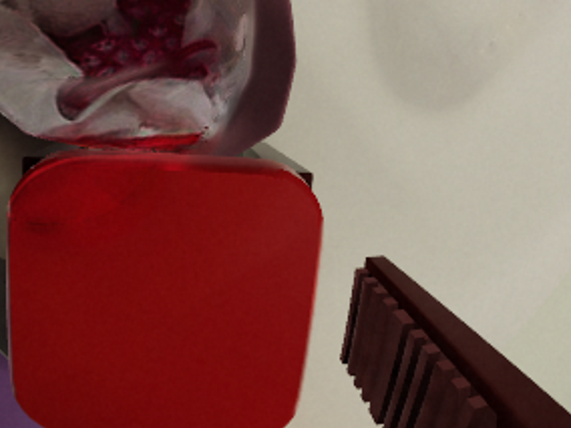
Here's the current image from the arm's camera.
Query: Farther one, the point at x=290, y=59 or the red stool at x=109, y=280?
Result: point at x=290, y=59
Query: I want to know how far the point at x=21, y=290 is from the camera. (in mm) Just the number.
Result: 368
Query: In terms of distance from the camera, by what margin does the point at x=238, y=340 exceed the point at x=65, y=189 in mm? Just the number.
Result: 56
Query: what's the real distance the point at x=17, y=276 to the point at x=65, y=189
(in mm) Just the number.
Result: 94
